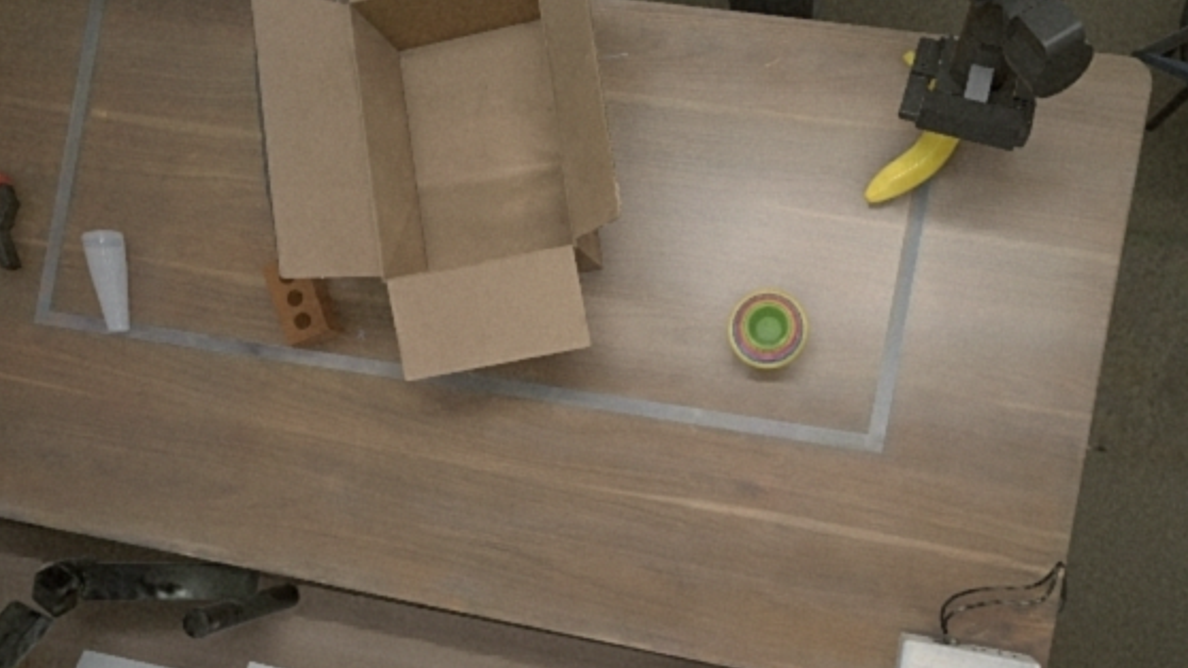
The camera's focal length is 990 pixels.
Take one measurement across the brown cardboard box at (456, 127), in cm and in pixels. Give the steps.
Physical size ≈ 34.5 cm
Endpoints: (262, 155), (606, 107)
Apparent size = √((606 - 262)² + (155 - 107)²) = 347 px
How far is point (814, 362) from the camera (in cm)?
110.7
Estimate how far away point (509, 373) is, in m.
1.155
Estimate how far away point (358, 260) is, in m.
1.021
